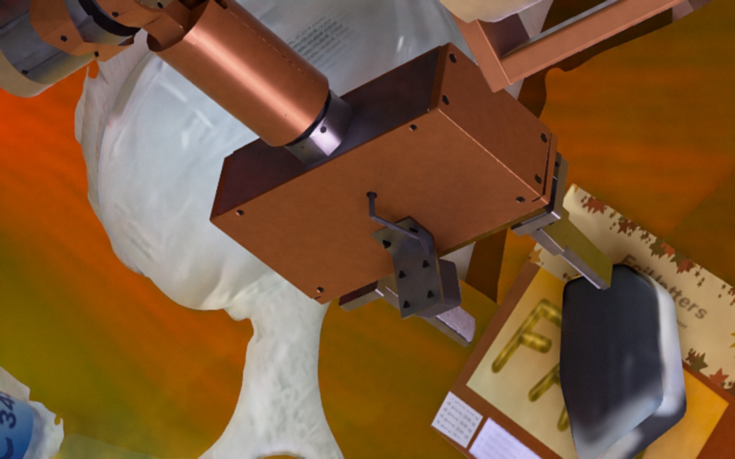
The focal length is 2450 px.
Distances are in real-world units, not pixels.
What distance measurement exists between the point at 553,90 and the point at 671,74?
86 millimetres

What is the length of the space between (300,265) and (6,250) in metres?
0.554

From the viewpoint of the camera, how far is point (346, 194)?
3.934ft

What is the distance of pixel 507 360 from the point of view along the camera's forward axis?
1365mm

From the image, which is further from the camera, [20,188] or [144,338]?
[20,188]

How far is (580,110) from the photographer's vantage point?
1397 mm

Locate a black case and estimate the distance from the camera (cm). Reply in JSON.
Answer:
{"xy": [634, 358], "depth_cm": 127.5}

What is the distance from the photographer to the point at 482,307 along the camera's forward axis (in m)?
1.396

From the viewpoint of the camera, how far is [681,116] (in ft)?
4.398

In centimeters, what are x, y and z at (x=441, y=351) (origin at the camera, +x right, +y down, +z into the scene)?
(4.3, 7.0, 140.7)

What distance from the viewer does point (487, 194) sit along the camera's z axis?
118.3 centimetres

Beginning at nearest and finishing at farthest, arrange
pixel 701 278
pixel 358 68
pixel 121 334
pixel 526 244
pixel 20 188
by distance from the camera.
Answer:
pixel 701 278 → pixel 526 244 → pixel 358 68 → pixel 121 334 → pixel 20 188

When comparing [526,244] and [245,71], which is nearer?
[245,71]

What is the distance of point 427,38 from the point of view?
1503 mm

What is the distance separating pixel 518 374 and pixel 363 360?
0.422 feet

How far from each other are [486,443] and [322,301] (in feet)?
0.482

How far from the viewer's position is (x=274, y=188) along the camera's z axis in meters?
1.204

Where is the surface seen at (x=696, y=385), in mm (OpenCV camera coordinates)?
(170, 81, 1264)
